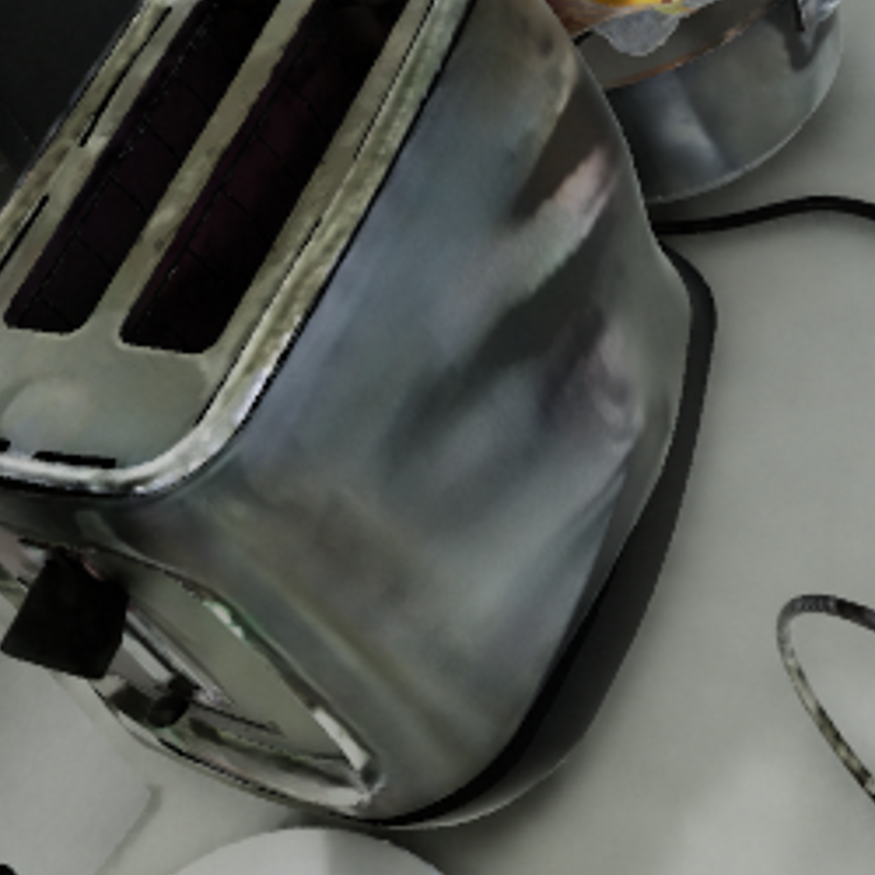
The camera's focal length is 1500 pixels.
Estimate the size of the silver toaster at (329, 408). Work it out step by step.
Real size ≈ 27.9 cm
Endpoints: (133, 737), (560, 25)
Size in the image = √((560 − 133)² + (737 − 25)²) = 830 px
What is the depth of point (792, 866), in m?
0.44
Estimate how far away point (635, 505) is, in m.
0.49
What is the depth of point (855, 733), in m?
0.45
